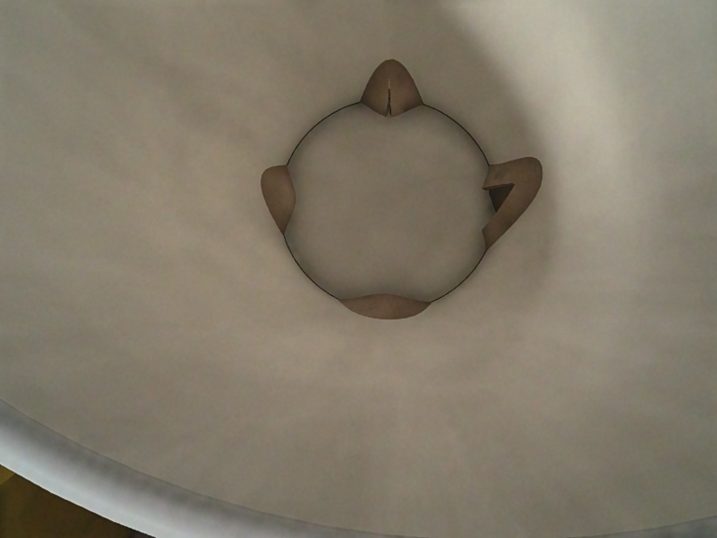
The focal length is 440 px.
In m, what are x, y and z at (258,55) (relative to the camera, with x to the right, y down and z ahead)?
(-0.020, -0.044, 0.090)

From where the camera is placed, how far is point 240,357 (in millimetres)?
39

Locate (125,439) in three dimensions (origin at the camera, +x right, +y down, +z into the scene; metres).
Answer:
(-0.011, 0.008, 0.021)

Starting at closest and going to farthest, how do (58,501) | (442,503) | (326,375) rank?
1. (442,503)
2. (326,375)
3. (58,501)

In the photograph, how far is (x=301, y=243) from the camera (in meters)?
0.122

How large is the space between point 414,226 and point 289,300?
0.053 meters

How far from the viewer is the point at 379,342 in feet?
0.220

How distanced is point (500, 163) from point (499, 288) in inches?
1.70

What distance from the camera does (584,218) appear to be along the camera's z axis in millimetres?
75

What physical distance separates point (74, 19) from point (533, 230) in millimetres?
86

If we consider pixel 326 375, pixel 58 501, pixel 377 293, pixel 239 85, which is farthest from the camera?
pixel 377 293

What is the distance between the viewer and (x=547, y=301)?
64 millimetres

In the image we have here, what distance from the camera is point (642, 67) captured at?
67 millimetres

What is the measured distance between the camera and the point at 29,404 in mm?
20

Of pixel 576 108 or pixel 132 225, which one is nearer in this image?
pixel 132 225

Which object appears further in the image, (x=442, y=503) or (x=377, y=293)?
(x=377, y=293)

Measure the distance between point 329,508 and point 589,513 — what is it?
1.1 centimetres

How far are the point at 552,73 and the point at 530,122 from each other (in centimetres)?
1.3

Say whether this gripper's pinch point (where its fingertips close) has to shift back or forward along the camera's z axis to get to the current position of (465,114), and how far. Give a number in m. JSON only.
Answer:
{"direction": "forward", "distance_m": 0.022}

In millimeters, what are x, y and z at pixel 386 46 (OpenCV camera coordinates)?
(7, -54, 106)

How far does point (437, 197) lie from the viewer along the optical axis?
0.403ft

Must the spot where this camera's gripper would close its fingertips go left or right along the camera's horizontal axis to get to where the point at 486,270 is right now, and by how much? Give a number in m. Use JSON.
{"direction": "right", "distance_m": 0.028}

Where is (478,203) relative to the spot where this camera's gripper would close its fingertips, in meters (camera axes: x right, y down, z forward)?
(0.029, -0.045, 0.025)

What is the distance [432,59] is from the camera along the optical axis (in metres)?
0.108

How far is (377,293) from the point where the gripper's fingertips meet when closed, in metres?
0.030

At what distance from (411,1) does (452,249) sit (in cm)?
6.0

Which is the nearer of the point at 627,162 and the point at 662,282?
the point at 662,282
